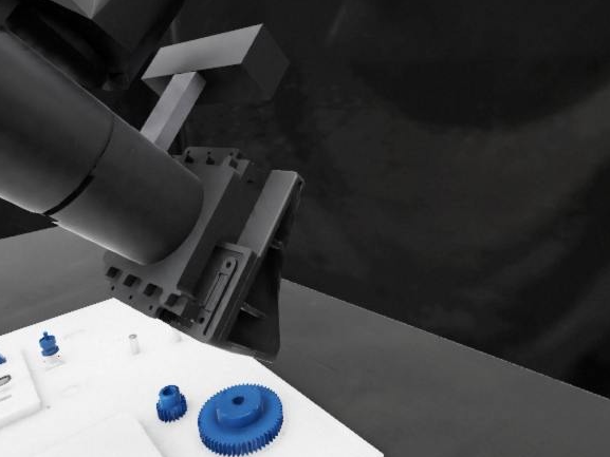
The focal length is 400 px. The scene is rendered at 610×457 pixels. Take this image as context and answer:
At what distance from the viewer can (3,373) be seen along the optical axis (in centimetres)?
35.1

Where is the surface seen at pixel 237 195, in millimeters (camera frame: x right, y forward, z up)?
(-36, 208, 17)

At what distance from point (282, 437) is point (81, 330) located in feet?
0.906

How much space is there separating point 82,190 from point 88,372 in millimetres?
272

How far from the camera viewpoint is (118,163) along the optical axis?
16.6 centimetres

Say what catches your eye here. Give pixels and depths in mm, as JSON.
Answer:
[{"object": "large blue gear", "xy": [234, 432], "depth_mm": 273}, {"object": "small blue gear", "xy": [176, 403], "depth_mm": 299}, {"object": "blue stepped cylinder", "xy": [45, 344], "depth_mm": 363}]

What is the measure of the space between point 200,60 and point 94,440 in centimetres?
25.6

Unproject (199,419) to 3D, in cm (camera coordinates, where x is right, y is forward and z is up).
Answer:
(-7.7, 28.7, -14.0)

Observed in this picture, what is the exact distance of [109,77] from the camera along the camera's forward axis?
0.601ft

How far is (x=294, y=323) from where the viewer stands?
17.18 inches

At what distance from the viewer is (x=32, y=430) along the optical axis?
0.296m

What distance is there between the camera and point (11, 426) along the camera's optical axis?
300mm

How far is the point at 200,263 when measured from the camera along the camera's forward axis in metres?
0.196

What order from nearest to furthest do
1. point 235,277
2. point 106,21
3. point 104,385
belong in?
point 106,21 < point 235,277 < point 104,385

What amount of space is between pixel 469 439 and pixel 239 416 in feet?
0.532

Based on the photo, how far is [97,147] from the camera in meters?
0.159

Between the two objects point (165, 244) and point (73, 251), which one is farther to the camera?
point (73, 251)

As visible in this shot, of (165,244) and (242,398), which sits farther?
(242,398)
